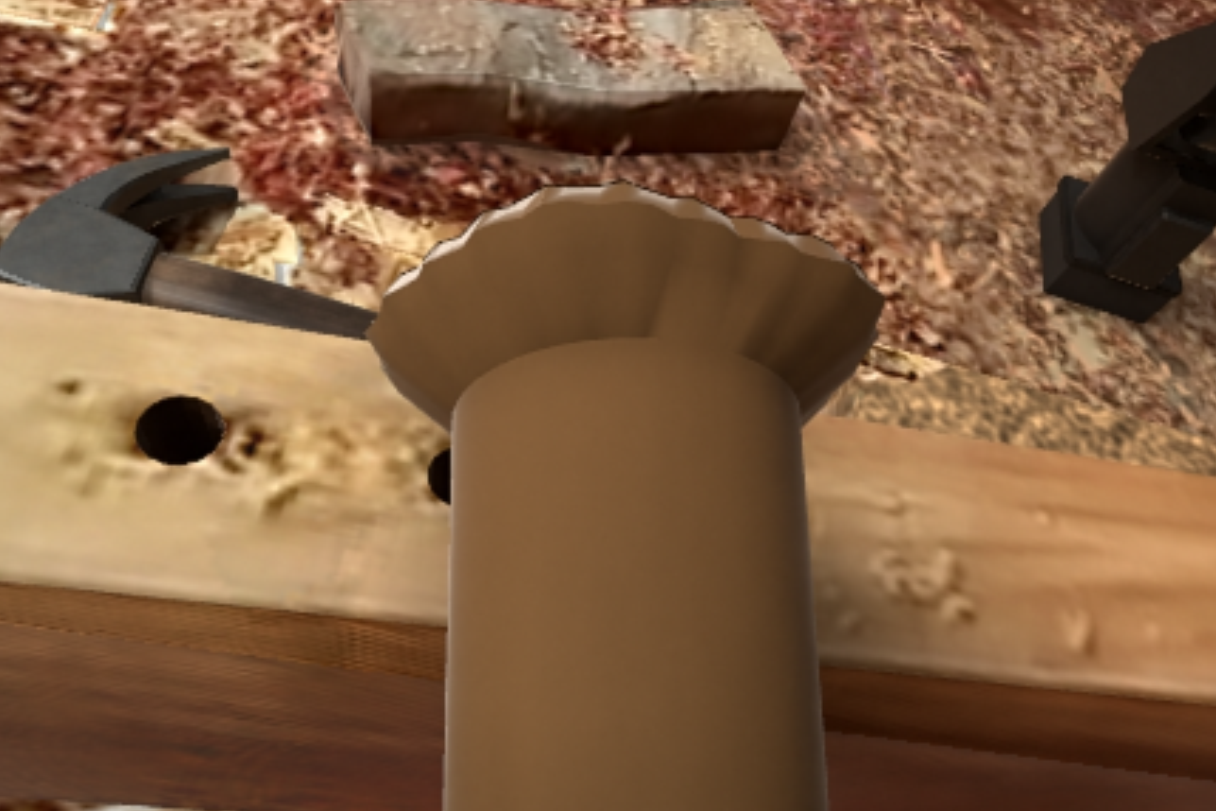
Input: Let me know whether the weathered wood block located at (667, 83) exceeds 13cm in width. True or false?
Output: False
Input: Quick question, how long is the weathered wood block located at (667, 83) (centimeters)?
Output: Probably 21.9cm.
